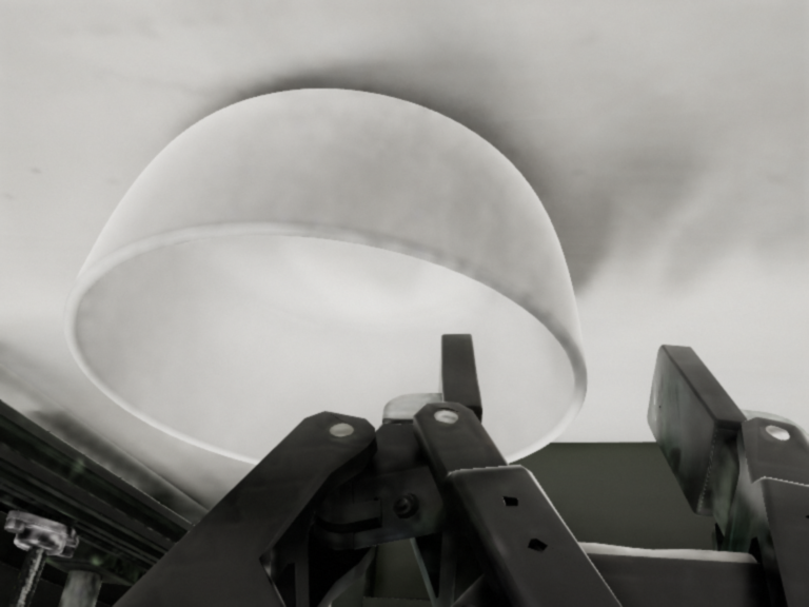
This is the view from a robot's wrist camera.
What's the horizontal offset of point 162,252 from the tool tip in this view? Give it in mm. -> 103 mm to the left
How far does point 6,95 sit from the gripper fingertips? Give it in mm. -> about 145 mm
How far left or right of the fingertips is point 780,296? Give it in mm. -> 68 mm to the right
How much should the hand move up or down, in its own frame, to line up with point 162,252? Give it in mm. -> 23 mm up
